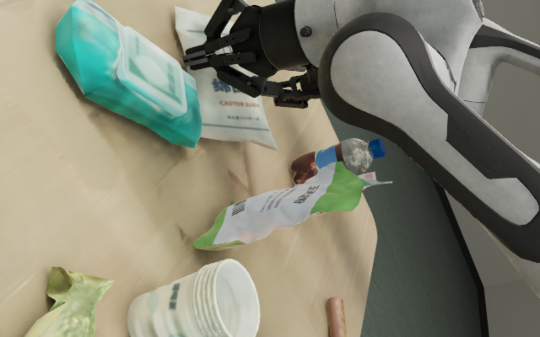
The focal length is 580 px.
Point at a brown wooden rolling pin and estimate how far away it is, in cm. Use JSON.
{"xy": [335, 306], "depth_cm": 91.3}
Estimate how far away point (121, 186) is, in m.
0.570
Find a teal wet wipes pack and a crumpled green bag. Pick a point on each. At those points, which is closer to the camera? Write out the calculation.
Teal wet wipes pack: pixel (168, 96), depth ~ 59.8 cm
Crumpled green bag: pixel (88, 289), depth ~ 44.0 cm
Depths: 44.0 < 59.8
Closer: crumpled green bag
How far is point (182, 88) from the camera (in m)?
0.629
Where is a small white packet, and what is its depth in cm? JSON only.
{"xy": [369, 180], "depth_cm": 82.3}
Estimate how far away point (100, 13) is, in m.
0.548
